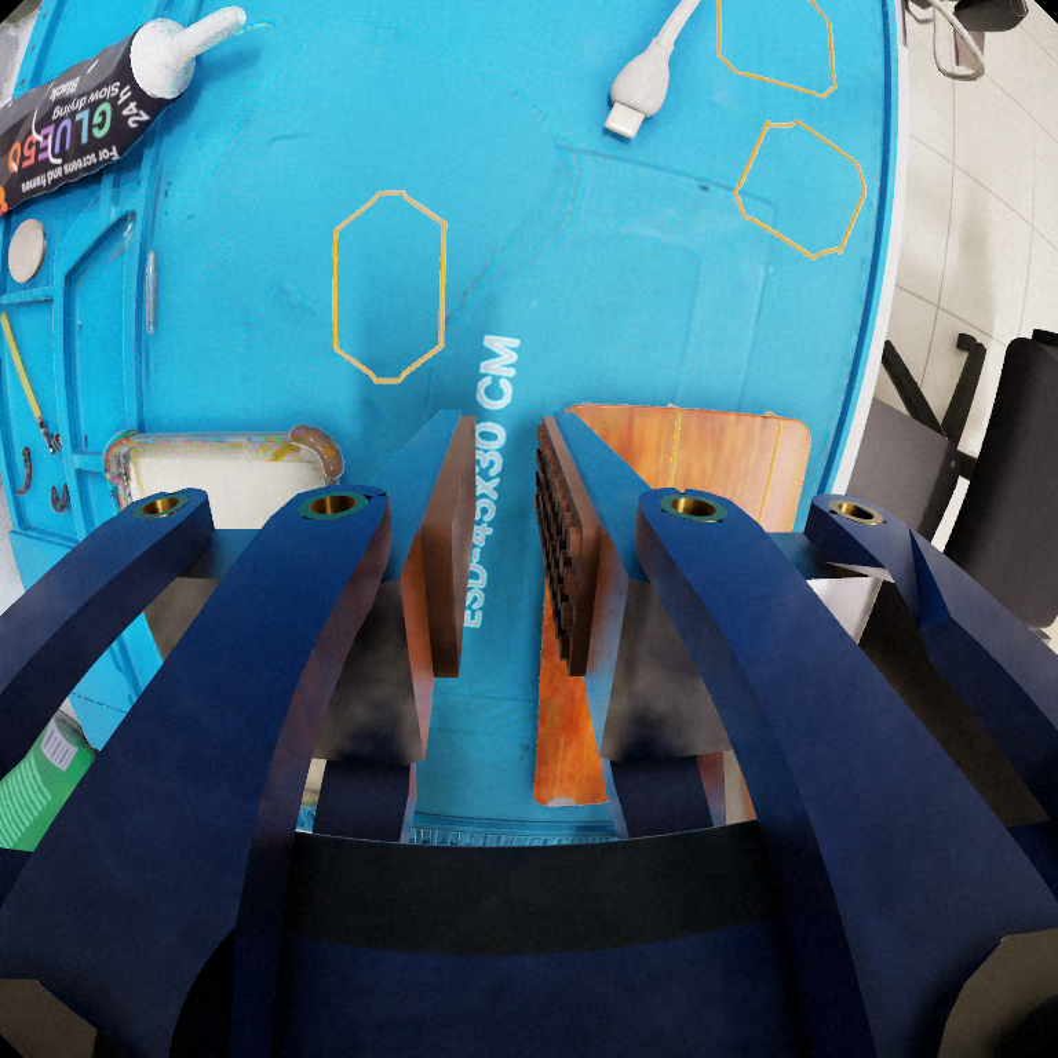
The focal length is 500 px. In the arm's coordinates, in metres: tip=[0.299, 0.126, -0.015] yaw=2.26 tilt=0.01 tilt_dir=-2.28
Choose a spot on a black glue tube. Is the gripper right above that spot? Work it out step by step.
Black glue tube: pixel (139, 112)
Spot straight below the gripper: (504, 425)
Error right in the picture ≈ -0.099 m
Error up in the picture ≈ 0.097 m
Picture right, in the arm's axes = (cos(yaw), sin(yaw)) = (cos(2.26), sin(2.26)) = (-0.636, 0.772)
Picture up, in the arm's axes = (-sin(yaw), cos(yaw)) = (-0.772, -0.636)
Move = error right · picture right + error up · picture up = -0.099 · (-0.636, 0.772) + 0.097 · (-0.772, -0.636) = (-0.012, -0.138) m
New position = tip + move = (0.299, 0.126) + (-0.012, -0.138) = (0.287, -0.012) m
Distance to move = √((-0.012)² + (-0.138)²) = 0.139 m
Lined up (within 0.02 m)? 0.139 ≥ 0.02, so no
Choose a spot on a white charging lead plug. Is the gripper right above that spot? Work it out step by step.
White charging lead plug: pixel (645, 91)
Spot straight below the gripper: (504, 425)
Error right in the picture ≈ 0.032 m
Error up in the picture ≈ 0.093 m
Picture right, in the arm's axes = (cos(yaw), sin(yaw)) = (cos(2.26), sin(2.26)) = (-0.636, 0.772)
Picture up, in the arm's axes = (-sin(yaw), cos(yaw)) = (-0.772, -0.636)
Move = error right · picture right + error up · picture up = 0.032 · (-0.636, 0.772) + 0.093 · (-0.772, -0.636) = (-0.092, -0.034) m
New position = tip + move = (0.299, 0.126) + (-0.092, -0.034) = (0.207, 0.092) m
Distance to move = √((-0.092)² + (-0.034)²) = 0.098 m
Lined up (within 0.02 m)? 0.098 ≥ 0.02, so no
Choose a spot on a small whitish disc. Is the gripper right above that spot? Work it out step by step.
Small whitish disc: pixel (30, 251)
Spot straight below the gripper: (504, 425)
Error right in the picture ≈ -0.165 m
Error up in the picture ≈ 0.073 m
Picture right, in the arm's axes = (cos(yaw), sin(yaw)) = (cos(2.26), sin(2.26)) = (-0.636, 0.772)
Picture up, in the arm's axes = (-sin(yaw), cos(yaw)) = (-0.772, -0.636)
Move = error right · picture right + error up · picture up = -0.165 · (-0.636, 0.772) + 0.073 · (-0.772, -0.636) = (0.049, -0.174) m
New position = tip + move = (0.299, 0.126) + (0.049, -0.174) = (0.348, -0.048) m
Distance to move = √(0.049² + (-0.174)²) = 0.181 m
Lined up (within 0.02 m)? 0.181 ≥ 0.02, so no
